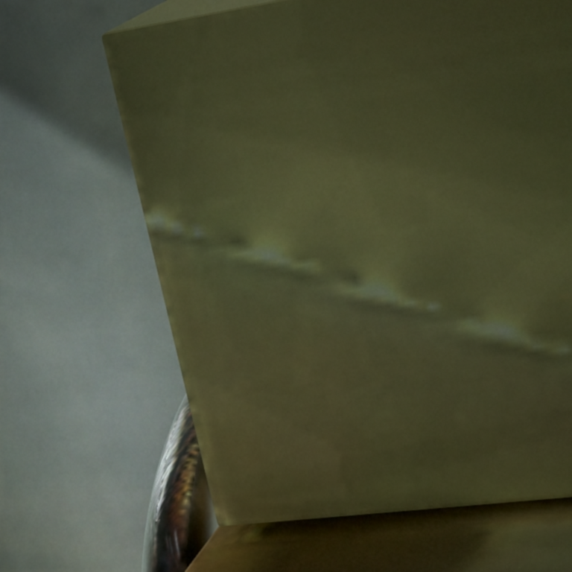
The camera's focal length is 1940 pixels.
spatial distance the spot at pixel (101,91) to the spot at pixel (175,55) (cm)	14.4
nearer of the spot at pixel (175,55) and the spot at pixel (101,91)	spot at pixel (175,55)
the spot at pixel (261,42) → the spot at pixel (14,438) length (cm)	23.1
